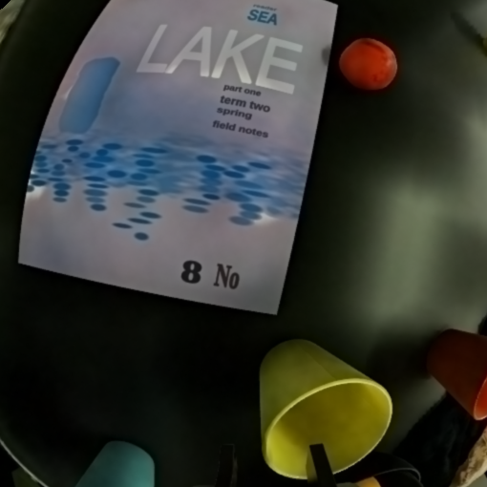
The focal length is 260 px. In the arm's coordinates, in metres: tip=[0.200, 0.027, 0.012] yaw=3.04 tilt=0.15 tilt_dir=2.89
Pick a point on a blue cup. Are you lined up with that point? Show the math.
Blue cup: pixel (105, 483)
Where the gripper would land: (265, 431)
Gap right in the image ~ -0.123 m
Gap up in the image ~ -0.068 m
Image right, in the arm's axes = (cos(yaw), sin(yaw)) = (cos(3.04), sin(3.04)) = (-0.995, 0.101)
Image up, in the arm's axes = (-sin(yaw), cos(yaw)) = (-0.101, -0.995)
Move = gap right * image right + gap up * image up = -0.123 * (-0.995, 0.101) + (-0.068) * (-0.101, -0.995) = (0.129, 0.055) m
New position = tip + move = (0.200, 0.027) + (0.129, 0.055) = (0.329, 0.082) m
Length of the move = sqrt(0.129**2 + 0.055**2) = 0.140 m
Lined up (within 0.02 m)? 0.140 >= 0.02, so no
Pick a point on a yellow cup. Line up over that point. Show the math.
Yellow cup: pixel (347, 431)
Where the gripper would land: (265, 431)
Gap right in the image ~ 0.057 m
Gap up in the image ~ -0.018 m
Image right, in the arm's axes = (cos(yaw), sin(yaw)) = (cos(3.04), sin(3.04)) = (-0.995, 0.101)
Image up, in the arm's axes = (-sin(yaw), cos(yaw)) = (-0.101, -0.995)
Move = gap right * image right + gap up * image up = 0.057 * (-0.995, 0.101) + (-0.018) * (-0.101, -0.995) = (-0.055, 0.024) m
New position = tip + move = (0.200, 0.027) + (-0.055, 0.024) = (0.145, 0.051) m
Length of the move = sqrt((-0.055)**2 + 0.024**2) = 0.060 m
Lined up already (within 0.02 m)? 0.060 >= 0.02, so no
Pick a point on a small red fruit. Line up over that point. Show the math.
Small red fruit: pixel (360, 56)
Where the gripper would land: (265, 431)
Gap right in the image ~ 0.074 m
Gap up in the image ~ 0.248 m
Image right, in the arm's axes = (cos(yaw), sin(yaw)) = (cos(3.04), sin(3.04)) = (-0.995, 0.101)
Image up, in the arm's axes = (-sin(yaw), cos(yaw)) = (-0.101, -0.995)
Move = gap right * image right + gap up * image up = 0.074 * (-0.995, 0.101) + 0.248 * (-0.101, -0.995) = (-0.099, -0.239) m
New position = tip + move = (0.200, 0.027) + (-0.099, -0.239) = (0.101, -0.212) m
Length of the move = sqrt((-0.099)**2 + (-0.239)**2) = 0.259 m
Lined up already (within 0.02 m)? 0.259 >= 0.02, so no
